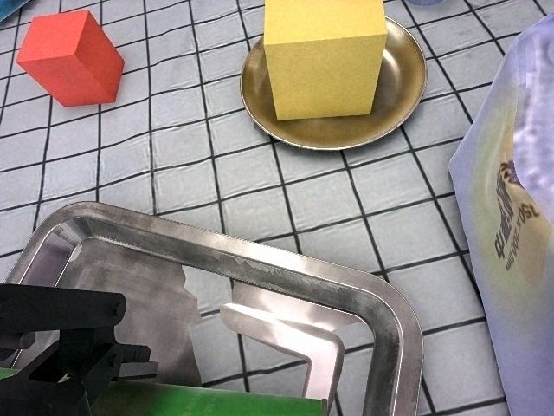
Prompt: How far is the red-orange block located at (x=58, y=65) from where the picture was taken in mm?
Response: 251

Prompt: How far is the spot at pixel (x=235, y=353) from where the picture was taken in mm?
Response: 192

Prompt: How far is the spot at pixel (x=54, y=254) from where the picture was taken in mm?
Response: 226

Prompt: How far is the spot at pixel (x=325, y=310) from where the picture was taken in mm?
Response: 196

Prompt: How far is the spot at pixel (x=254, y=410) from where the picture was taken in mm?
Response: 136

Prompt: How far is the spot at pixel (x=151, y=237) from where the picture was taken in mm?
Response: 215

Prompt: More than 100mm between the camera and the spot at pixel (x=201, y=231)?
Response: yes

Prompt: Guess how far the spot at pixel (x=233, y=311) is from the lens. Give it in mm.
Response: 203

